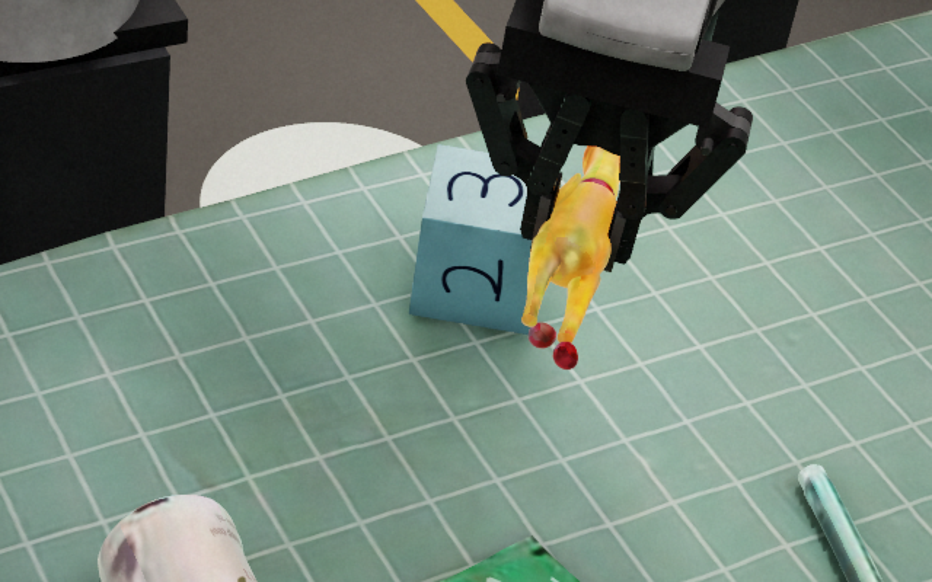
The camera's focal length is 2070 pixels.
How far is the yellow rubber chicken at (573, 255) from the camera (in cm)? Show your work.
Physical size ≈ 3.7 cm
Edge pixels: (531, 243), (605, 265)
Apparent size = sqrt((605 - 531)^2 + (265 - 243)^2) = 77 px
Distance = focal length * physical size / apparent size = 2070 * 3.7 / 77 = 99.5 cm
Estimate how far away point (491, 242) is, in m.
1.098
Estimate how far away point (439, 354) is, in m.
1.119
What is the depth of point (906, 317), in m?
1.190
